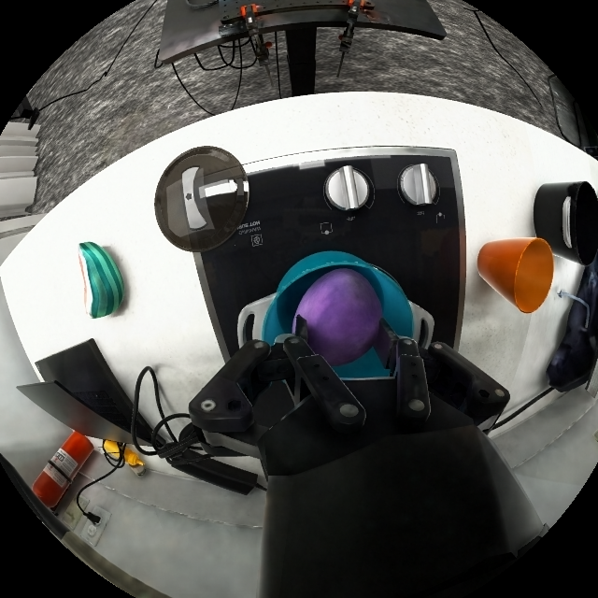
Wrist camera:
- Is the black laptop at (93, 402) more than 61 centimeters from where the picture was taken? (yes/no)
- No
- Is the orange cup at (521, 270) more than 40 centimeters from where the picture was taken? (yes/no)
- No
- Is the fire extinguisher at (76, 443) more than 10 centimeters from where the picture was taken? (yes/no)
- Yes
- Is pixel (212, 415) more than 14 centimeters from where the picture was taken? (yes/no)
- No
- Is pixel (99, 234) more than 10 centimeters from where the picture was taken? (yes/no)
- Yes
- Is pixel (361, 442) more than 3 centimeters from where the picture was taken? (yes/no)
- Yes
